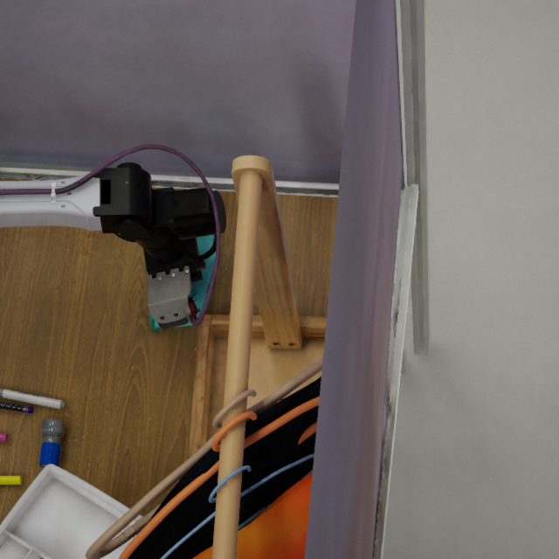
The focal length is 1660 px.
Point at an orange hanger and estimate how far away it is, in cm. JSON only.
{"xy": [163, 512], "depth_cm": 179.3}
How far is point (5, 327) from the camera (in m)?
2.420
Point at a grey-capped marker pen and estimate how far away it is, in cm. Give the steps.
Position in the image: (51, 403)
Opposite edges: (2, 393), (66, 405)
Apparent size = √((66 - 2)² + (405 - 393)²) = 65 px
Real size ≈ 9.4 cm
Distance = focal length × real size / apparent size = 1660 × 9.4 / 65 = 240.1 cm
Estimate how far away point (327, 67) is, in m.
2.210
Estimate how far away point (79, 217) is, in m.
2.097
